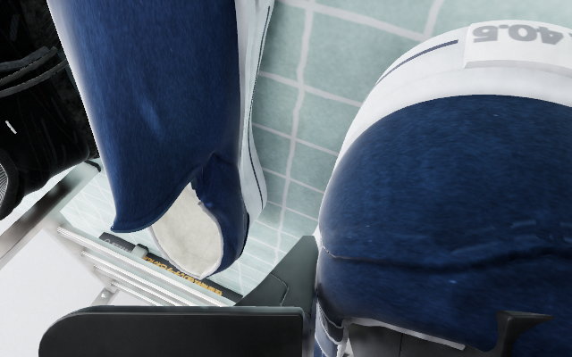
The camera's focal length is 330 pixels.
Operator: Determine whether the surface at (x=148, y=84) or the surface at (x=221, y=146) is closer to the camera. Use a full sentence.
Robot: Between the surface at (x=148, y=84) and the surface at (x=221, y=146), the one that comes first in depth is the surface at (x=148, y=84).
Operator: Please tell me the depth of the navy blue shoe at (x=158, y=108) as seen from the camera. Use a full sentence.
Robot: The image puts the navy blue shoe at (x=158, y=108) at a depth of 120 mm.
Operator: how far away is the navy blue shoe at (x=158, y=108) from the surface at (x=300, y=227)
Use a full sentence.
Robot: The distance separating the surface at (x=300, y=227) and the navy blue shoe at (x=158, y=108) is roughly 177 mm.
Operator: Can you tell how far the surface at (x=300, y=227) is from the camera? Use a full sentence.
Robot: Looking through the camera, the surface at (x=300, y=227) is about 273 mm away.
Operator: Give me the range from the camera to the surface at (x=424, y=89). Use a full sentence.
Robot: The range from the camera to the surface at (x=424, y=89) is 67 mm.
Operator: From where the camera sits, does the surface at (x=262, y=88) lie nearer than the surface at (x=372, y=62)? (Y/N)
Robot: N
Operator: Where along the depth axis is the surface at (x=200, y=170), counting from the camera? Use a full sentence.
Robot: The surface at (x=200, y=170) has a depth from the camera of 153 mm.
